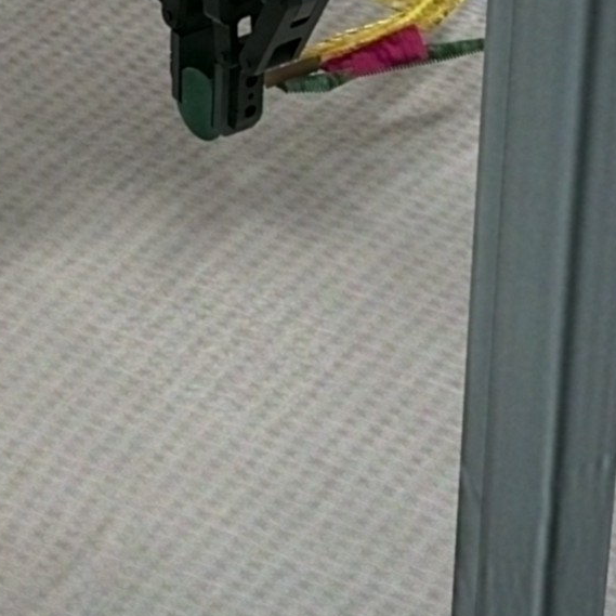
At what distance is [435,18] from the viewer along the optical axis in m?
2.002

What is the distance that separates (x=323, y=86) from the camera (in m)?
1.943

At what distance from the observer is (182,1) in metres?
1.896

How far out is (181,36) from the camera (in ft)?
6.255

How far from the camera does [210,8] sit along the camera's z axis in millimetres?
1866

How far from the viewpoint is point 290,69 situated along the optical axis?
1.941 meters
